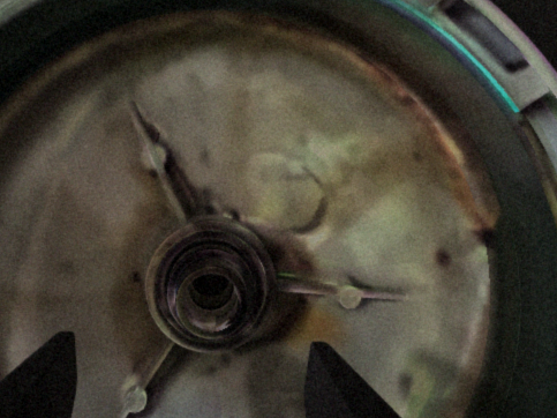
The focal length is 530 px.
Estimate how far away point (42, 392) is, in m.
0.082
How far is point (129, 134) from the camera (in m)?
0.166
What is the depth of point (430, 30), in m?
0.128
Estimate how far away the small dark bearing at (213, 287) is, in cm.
14.6
